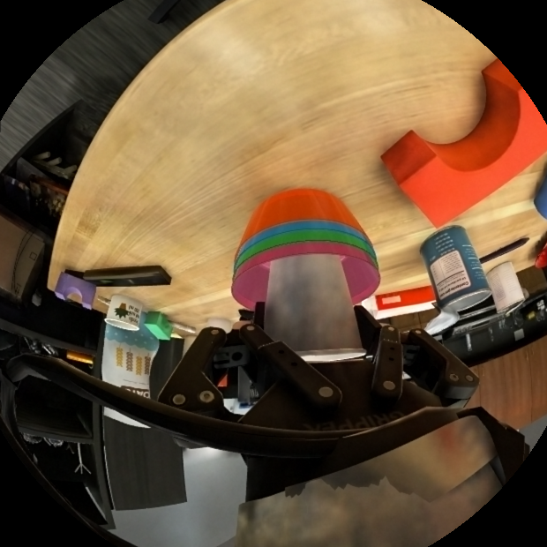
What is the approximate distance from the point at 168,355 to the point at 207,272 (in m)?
0.82

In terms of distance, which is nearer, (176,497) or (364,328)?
(364,328)

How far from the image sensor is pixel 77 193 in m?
0.14

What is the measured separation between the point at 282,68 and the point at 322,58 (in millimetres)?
23

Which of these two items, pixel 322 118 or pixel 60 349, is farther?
pixel 60 349

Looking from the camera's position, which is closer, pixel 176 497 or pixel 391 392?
pixel 391 392

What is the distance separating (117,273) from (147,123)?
23.8cm

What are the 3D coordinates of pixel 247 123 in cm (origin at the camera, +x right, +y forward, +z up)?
(-1.7, 11.5, 9.7)

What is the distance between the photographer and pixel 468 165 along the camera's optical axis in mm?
94

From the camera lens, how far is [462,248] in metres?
0.18

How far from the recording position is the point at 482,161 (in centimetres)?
8.6

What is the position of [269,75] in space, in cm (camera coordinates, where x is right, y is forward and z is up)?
(-0.2, 8.6, 11.3)

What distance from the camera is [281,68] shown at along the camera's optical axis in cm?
8.2

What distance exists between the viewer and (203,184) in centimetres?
15.9

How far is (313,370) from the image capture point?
0.245 feet

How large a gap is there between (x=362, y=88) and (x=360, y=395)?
161 mm

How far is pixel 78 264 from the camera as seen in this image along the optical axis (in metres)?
0.26
